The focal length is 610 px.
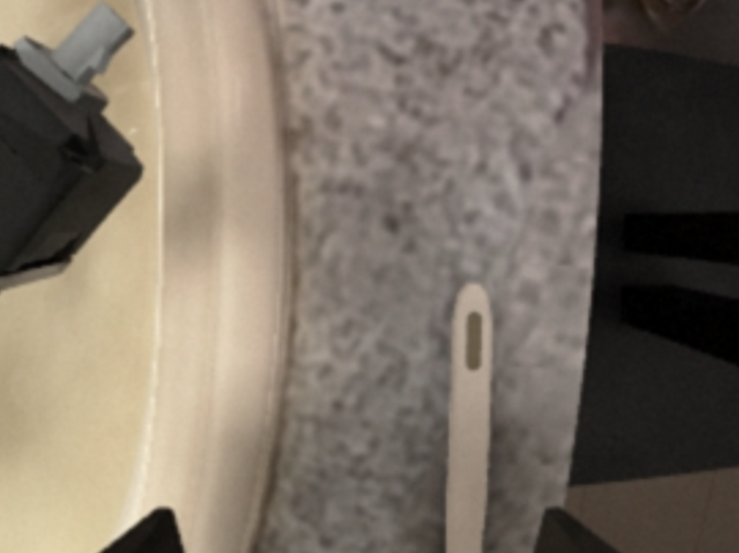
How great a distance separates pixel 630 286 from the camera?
0.741m

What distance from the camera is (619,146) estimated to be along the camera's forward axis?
2.428ft

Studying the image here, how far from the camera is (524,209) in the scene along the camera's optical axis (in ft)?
0.610

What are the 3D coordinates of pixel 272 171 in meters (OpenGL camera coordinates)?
(-0.028, 0.030, -0.172)

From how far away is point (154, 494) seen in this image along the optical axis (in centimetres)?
18.7

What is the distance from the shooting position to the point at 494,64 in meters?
0.182

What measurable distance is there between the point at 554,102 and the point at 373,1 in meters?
0.065

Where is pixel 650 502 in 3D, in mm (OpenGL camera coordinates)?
(553, -433, -1049)

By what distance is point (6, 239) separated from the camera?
6.7 centimetres

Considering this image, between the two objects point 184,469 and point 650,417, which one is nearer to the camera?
point 184,469

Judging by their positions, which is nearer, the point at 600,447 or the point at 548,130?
the point at 548,130

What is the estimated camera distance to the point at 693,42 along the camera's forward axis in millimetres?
984

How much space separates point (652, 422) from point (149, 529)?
82.6 cm

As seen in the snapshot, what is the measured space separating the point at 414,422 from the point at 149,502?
0.311 feet

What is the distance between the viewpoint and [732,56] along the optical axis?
98.9 centimetres

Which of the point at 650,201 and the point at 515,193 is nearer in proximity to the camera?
the point at 515,193

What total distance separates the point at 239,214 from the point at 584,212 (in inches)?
4.20
